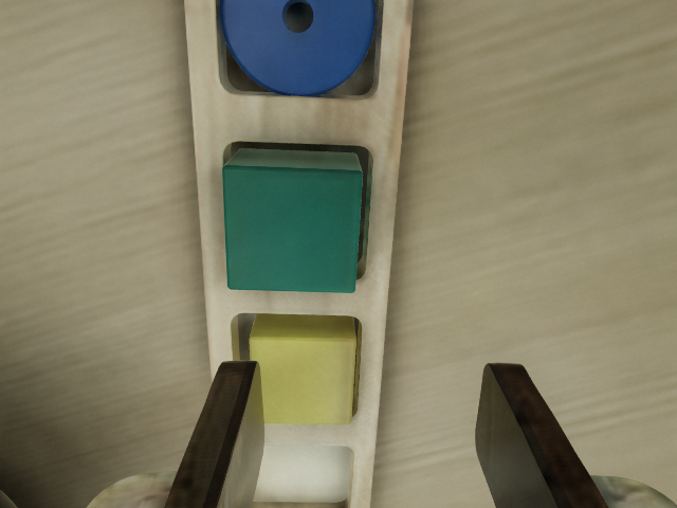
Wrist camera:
Operator: Which is closer to the camera if you compare the green block seen at (274, 249) and the point at (146, 477)?
Robot: When the green block seen at (274, 249) and the point at (146, 477) are compared by distance to the camera, the closer is the point at (146, 477).
Operator: depth from camera for the point at (123, 316)
Robot: The point at (123, 316) lies at roughly 16.2 cm from the camera.
Operator: Is the point at (239, 130) out past 28 cm from the camera? Reply YES or NO.
Robot: NO
Operator: The point at (413, 421) vs the point at (13, 26): is the first one farther from the camera? Reply YES or NO.
Robot: YES
Operator: Give the depth of the point at (675, 60) relative to the camera.
Robot: The point at (675, 60) appears at a camera distance of 13.5 cm.
